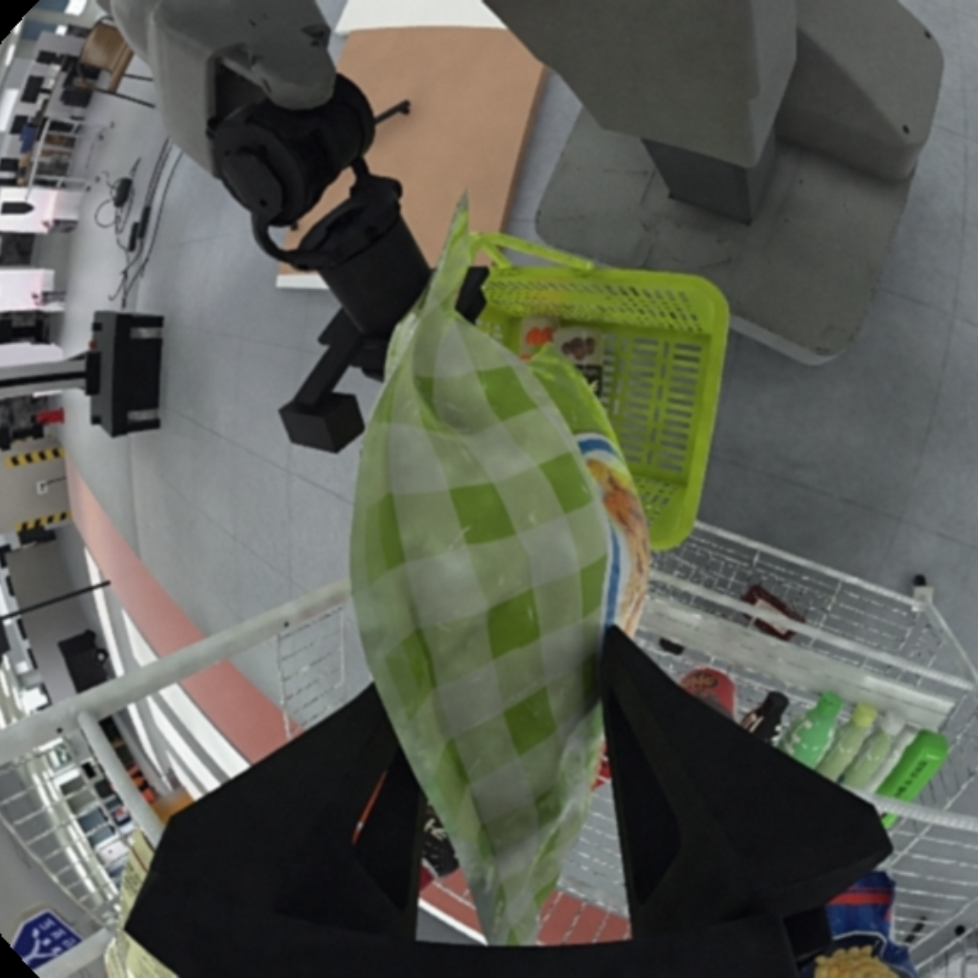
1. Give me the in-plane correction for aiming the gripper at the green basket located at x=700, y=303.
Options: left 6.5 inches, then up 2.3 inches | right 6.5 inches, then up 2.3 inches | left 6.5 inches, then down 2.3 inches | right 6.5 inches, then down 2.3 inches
right 6.5 inches, then up 2.3 inches
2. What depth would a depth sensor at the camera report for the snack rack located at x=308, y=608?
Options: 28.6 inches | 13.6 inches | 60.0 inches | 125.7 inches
13.6 inches
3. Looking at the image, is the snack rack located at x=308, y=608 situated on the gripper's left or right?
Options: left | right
left
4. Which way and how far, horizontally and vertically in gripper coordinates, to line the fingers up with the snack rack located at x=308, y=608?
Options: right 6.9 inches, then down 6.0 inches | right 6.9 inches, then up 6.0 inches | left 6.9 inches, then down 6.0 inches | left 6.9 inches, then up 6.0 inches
left 6.9 inches, then down 6.0 inches
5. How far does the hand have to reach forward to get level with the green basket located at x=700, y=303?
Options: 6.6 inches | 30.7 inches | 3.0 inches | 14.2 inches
14.2 inches
